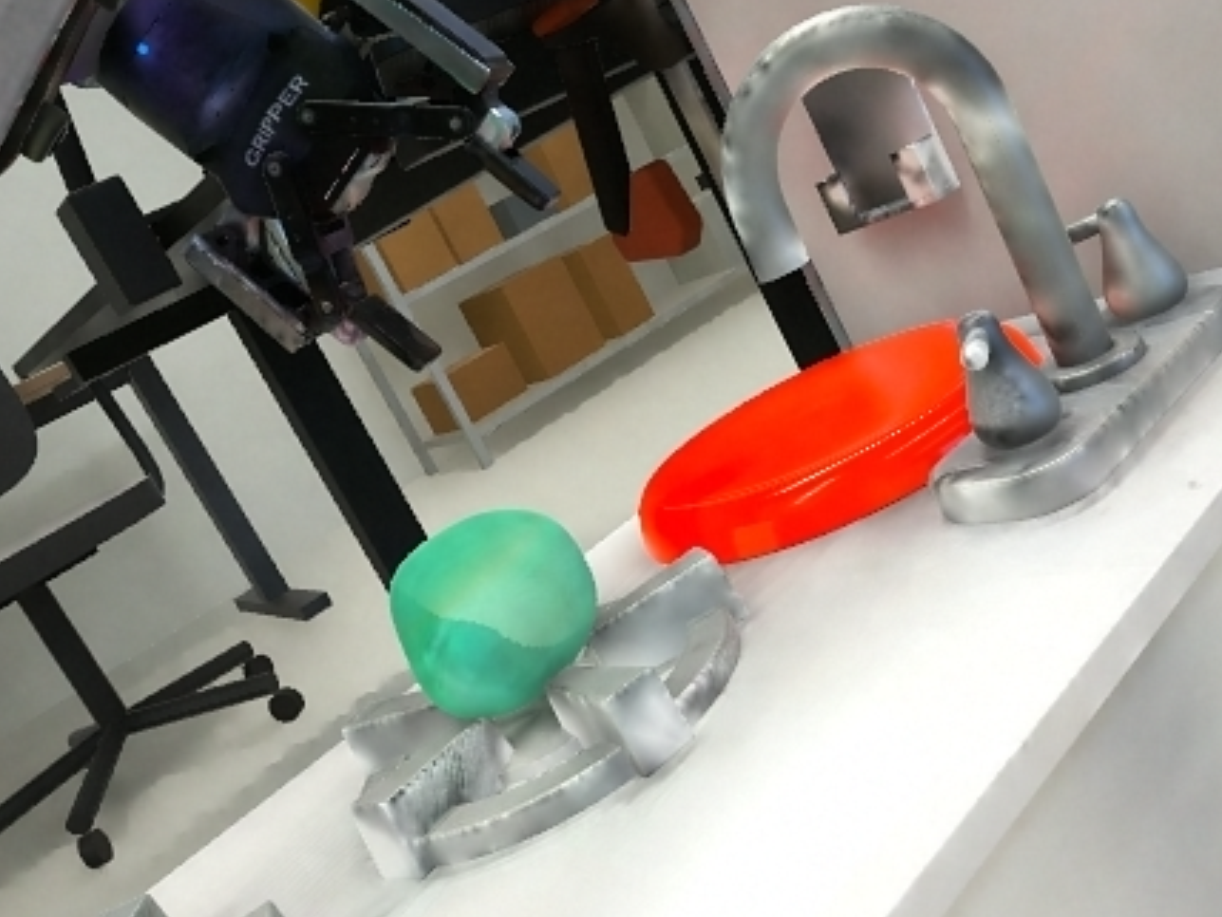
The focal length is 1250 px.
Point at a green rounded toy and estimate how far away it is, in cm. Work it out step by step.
Location: (502, 636)
Endpoints: (404, 657), (589, 564)
Apparent size = sqrt((589 - 404)^2 + (657 - 564)^2) = 207 px
Actual size ≈ 6.3 cm
Depth = focal length * actual size / apparent size = 1250 * 6.3 / 207 = 38.0 cm
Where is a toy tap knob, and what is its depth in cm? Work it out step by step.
Location: (1140, 289)
Endpoints: (1099, 206), (1160, 313)
Apparent size = sqrt((1160 - 1099)^2 + (313 - 206)^2) = 123 px
Actual size ≈ 4.4 cm
Depth = focal length * actual size / apparent size = 1250 * 4.4 / 123 = 44.7 cm
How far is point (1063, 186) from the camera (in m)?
0.541
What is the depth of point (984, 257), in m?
0.587
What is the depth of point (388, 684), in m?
2.085
